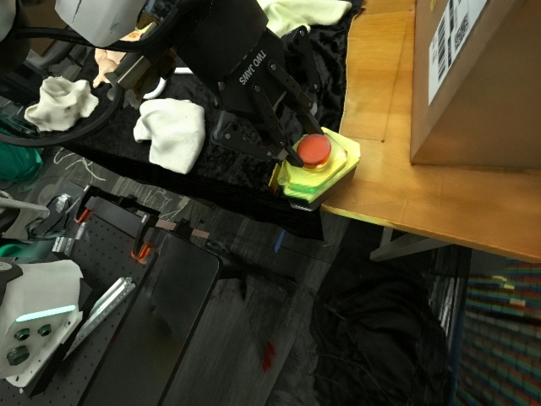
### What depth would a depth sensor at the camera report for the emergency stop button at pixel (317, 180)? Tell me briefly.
About 0.263 m.

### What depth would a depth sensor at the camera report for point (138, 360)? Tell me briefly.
About 0.405 m.

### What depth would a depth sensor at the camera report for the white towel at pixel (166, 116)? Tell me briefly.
About 0.444 m.

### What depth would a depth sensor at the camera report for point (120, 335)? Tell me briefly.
About 0.431 m.

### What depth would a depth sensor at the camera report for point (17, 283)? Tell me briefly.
About 0.343 m.

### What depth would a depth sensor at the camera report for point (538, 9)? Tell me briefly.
About 0.141 m.

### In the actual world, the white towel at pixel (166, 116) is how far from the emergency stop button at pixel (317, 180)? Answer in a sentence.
I'd say 0.367 m.

